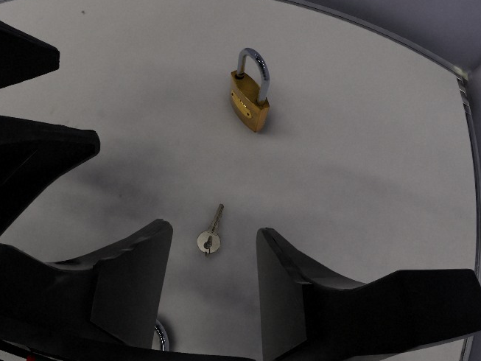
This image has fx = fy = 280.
In the left-right direction, how far is the small brass padlock @ (246, 104) from the fingers (cm)? Tell me briefly.
1.8 centimeters to the right or so.
which way to nudge the arm for the point at (78, 81), left or right
Tell me briefly.
left
Along the approach axis only, how far from the fingertips to the small brass padlock @ (246, 104) (cm)? Tell me briefly.
12.7 centimeters along the approach axis.
From the wrist camera view, is the point at (105, 121) on the gripper's left side? (yes/no)
yes
